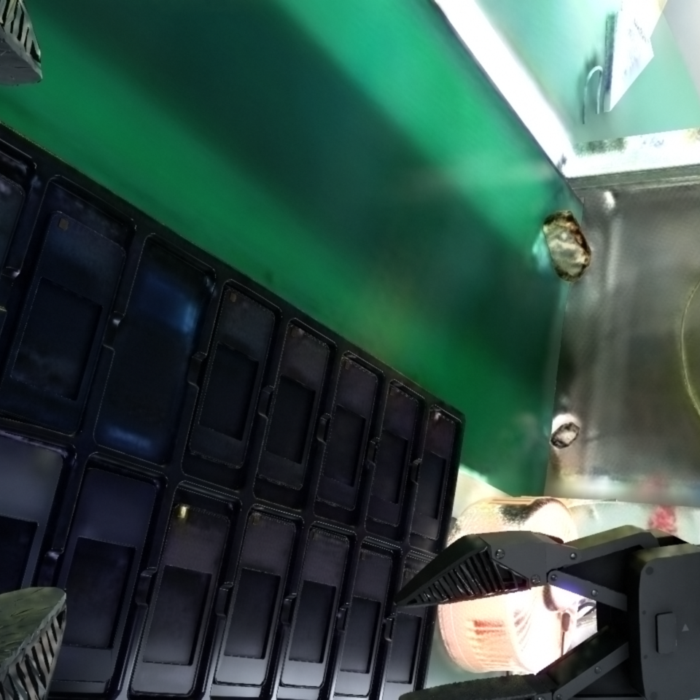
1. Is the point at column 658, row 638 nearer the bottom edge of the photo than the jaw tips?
yes
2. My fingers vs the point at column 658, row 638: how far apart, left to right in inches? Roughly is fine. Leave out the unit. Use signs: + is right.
+6
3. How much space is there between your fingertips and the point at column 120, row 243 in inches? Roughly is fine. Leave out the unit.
14
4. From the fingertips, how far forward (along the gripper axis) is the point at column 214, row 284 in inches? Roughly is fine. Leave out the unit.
15
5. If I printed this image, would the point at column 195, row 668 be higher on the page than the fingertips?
no
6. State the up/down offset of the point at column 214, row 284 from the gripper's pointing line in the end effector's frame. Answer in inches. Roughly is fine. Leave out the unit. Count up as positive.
+1
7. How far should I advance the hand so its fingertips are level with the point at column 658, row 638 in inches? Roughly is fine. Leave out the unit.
12
